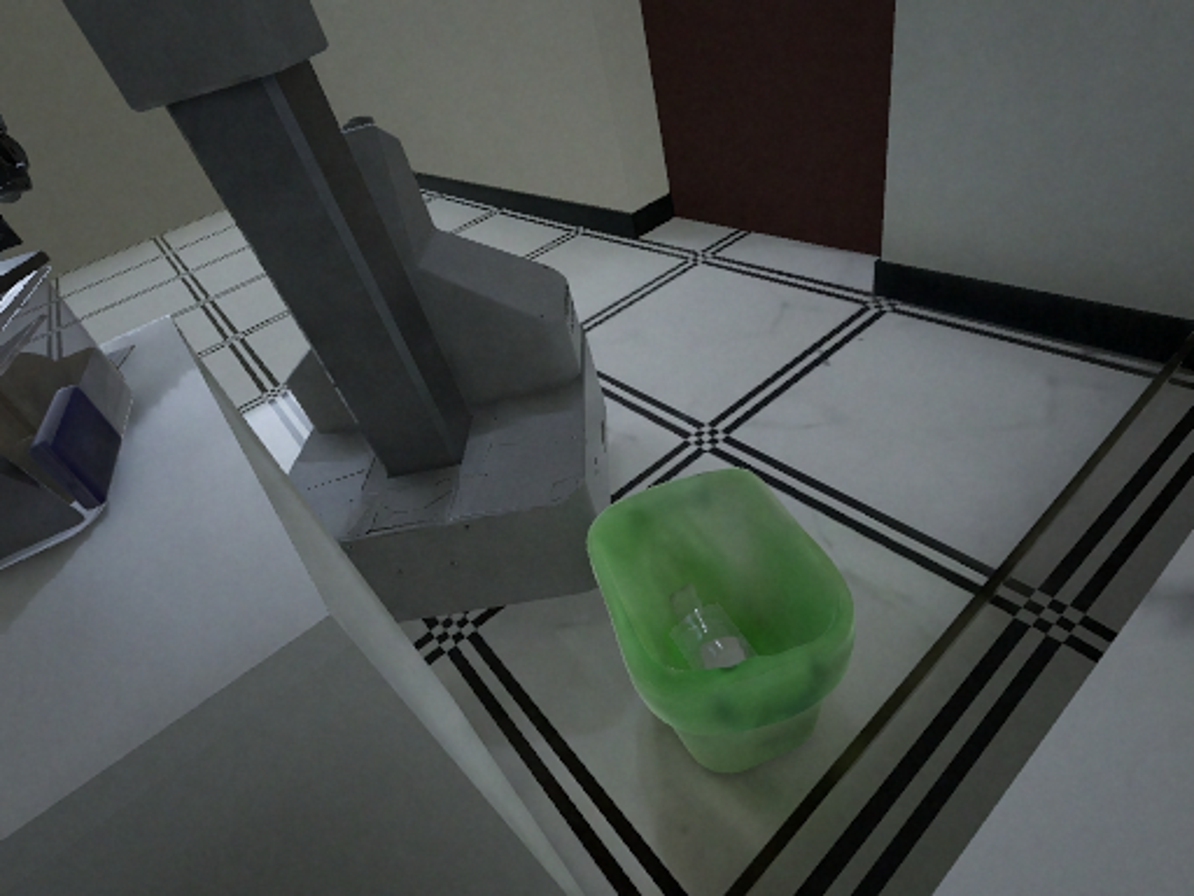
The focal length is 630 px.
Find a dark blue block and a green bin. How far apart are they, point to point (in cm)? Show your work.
Dark blue block: pixel (96, 449), depth ≈ 32.8 cm
Green bin: pixel (742, 554), depth ≈ 86.0 cm
Offset in the image plane ≈ 48.4 cm
Depth offset = 86.0 - 32.8 = 53.2 cm
Total distance = √(offset in the image plane² + depth offset²) = √(48.4² + 53.2²) = 71.9 cm
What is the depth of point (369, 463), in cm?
98.9
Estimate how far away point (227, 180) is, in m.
0.675
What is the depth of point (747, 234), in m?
1.913
